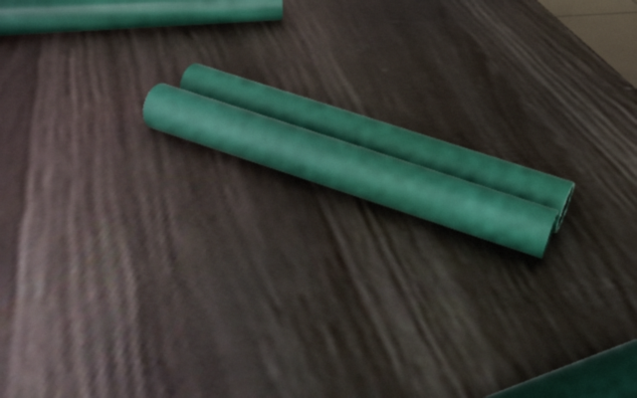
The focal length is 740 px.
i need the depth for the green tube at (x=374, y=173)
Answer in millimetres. 289 millimetres
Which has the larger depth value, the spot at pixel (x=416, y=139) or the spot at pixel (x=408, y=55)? The spot at pixel (x=408, y=55)
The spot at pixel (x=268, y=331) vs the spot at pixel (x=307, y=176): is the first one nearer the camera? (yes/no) Yes
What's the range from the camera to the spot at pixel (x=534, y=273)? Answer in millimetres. 273 millimetres
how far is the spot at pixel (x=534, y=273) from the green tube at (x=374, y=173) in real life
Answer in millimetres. 71 millimetres
